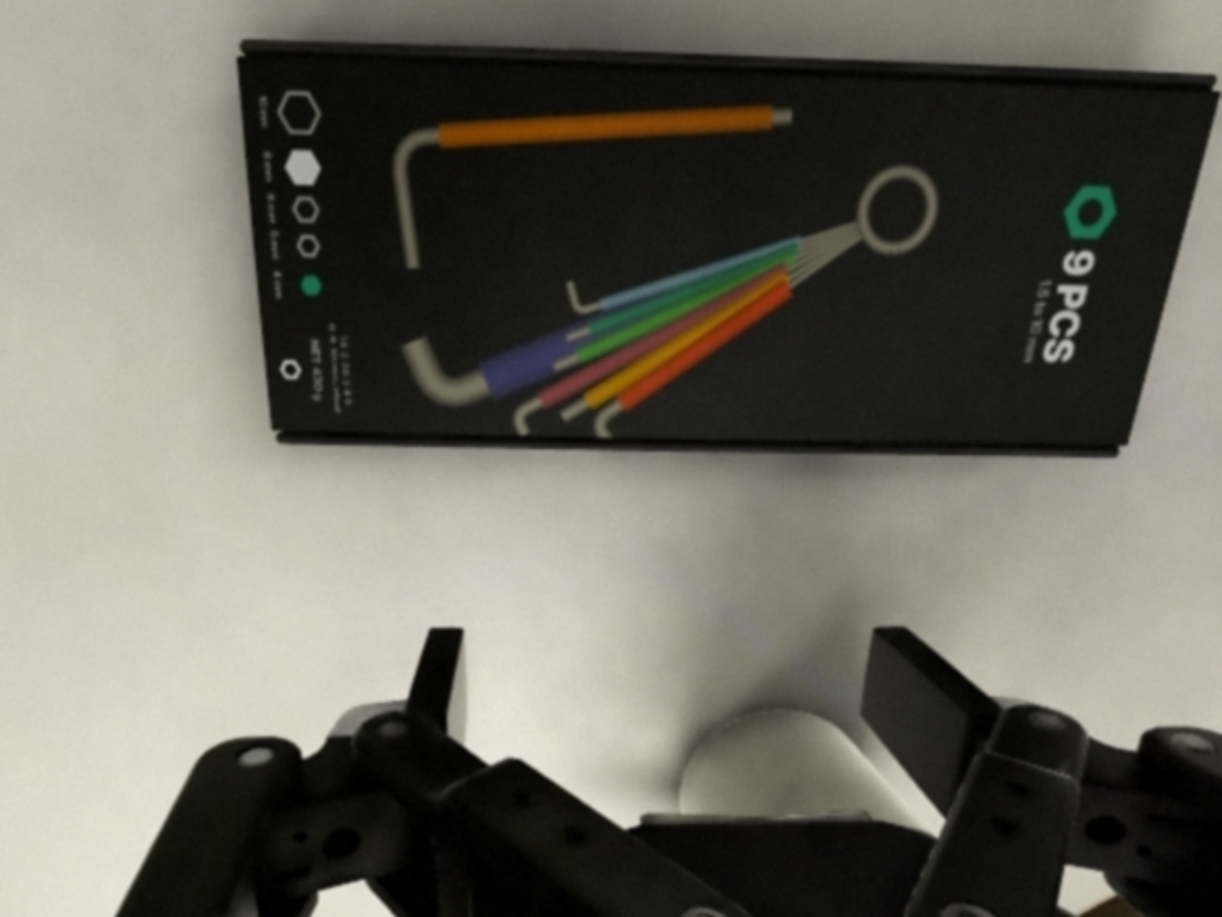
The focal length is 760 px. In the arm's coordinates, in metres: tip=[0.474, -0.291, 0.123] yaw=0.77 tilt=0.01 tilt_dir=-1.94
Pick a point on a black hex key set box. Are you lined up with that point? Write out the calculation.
Black hex key set box: pixel (620, 244)
Where the gripper would land: (615, 531)
Gap right in the image: about -0.005 m
Gap up in the image: about 0.088 m
Image right, in the arm's axes = (cos(yaw), sin(yaw)) = (cos(0.77), sin(0.77)) = (0.718, 0.696)
Image up, in the arm's axes = (-sin(yaw), cos(yaw)) = (-0.696, 0.718)
Move = gap right * image right + gap up * image up = -0.005 * (0.718, 0.696) + 0.088 * (-0.696, 0.718) = (-0.065, 0.060) m
Target = tip + move = (0.474, -0.291) + (-0.065, 0.060) = (0.409, -0.231) m
Length of the move = sqrt((-0.065)^2 + 0.060^2) = 0.088 m
Lined up (within 0.02 m)? 0.088 >= 0.02, so no
